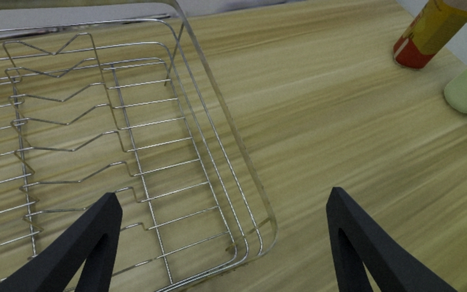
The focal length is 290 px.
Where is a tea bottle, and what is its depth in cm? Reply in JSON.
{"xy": [438, 32], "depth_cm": 47.6}
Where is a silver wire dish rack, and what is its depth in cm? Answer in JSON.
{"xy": [223, 105], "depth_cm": 27.9}
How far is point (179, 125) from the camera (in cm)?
38.7
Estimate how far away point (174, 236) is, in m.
0.310
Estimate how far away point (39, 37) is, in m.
0.425
